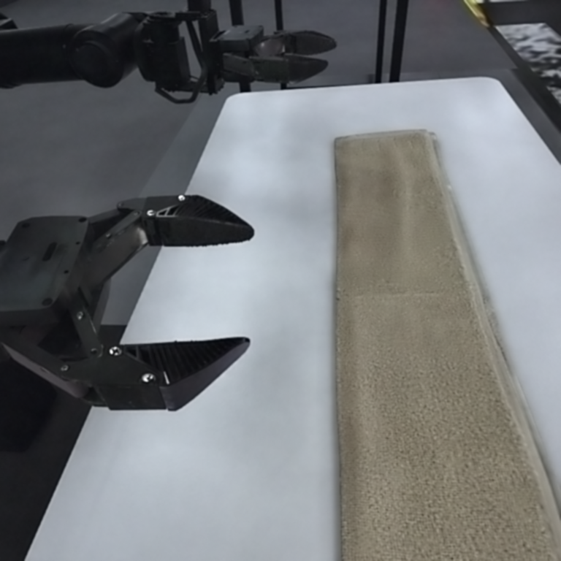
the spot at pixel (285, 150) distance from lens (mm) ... 823
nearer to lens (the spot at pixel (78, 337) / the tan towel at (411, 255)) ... spot at pixel (78, 337)
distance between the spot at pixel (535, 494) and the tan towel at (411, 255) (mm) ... 295
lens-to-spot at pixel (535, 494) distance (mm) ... 347
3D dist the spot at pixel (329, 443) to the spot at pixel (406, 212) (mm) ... 354
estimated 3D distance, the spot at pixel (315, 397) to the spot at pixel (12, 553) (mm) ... 721
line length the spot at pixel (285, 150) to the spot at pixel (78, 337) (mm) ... 623
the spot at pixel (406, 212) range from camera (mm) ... 631
